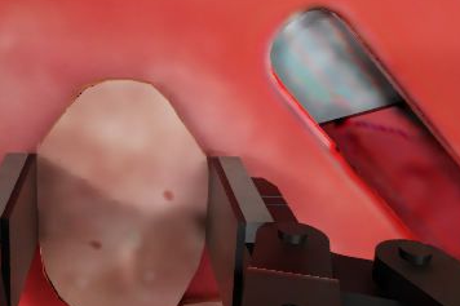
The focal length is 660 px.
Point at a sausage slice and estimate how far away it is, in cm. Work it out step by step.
Position in the image: (142, 238)
Edge pixels: (37, 205), (206, 205)
Apparent size = 206 - 37 = 169 px
True size ≈ 3.9 cm
Depth = focal length × true size / apparent size = 660 × 3.9 / 169 = 15.2 cm
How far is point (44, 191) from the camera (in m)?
0.151
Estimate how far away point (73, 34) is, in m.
0.151
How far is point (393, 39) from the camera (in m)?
0.153
